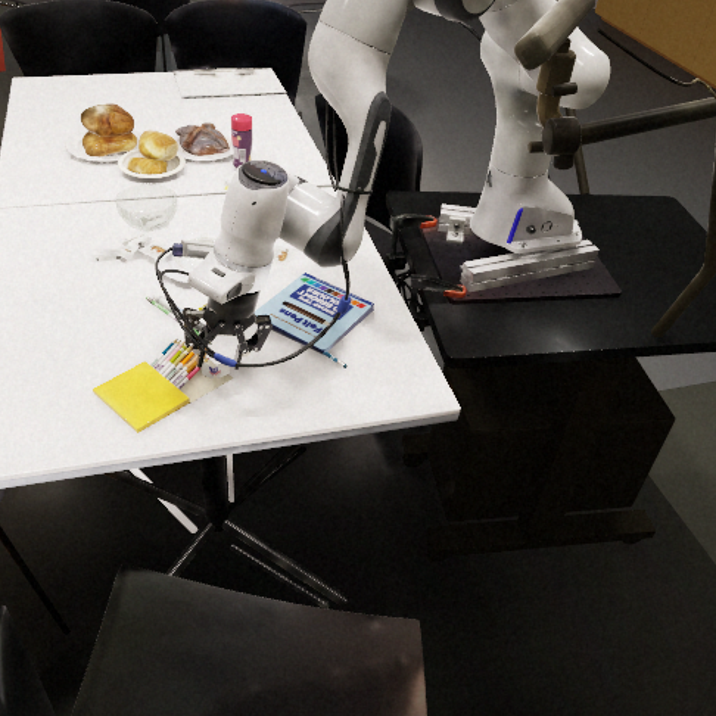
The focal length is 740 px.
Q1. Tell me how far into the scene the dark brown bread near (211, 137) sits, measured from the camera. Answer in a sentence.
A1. The camera sees the dark brown bread near (211, 137) at a depth of 1.82m.

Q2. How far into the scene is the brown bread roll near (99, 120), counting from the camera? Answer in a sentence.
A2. The brown bread roll near (99, 120) has a depth from the camera of 1.74m.

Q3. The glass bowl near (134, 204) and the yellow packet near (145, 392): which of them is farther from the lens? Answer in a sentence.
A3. Between the glass bowl near (134, 204) and the yellow packet near (145, 392), the one lying at greater depth is the glass bowl.

